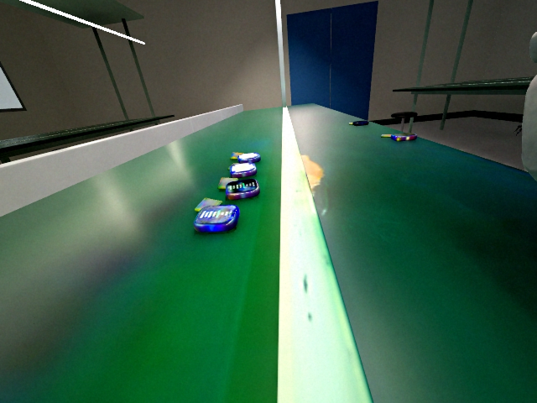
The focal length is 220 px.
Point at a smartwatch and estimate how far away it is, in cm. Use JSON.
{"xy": [249, 170], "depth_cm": 40.1}
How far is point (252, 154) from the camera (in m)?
0.500
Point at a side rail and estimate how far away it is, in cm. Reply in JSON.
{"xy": [315, 310], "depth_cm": 14.2}
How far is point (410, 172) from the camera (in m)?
0.344
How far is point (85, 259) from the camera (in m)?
0.227
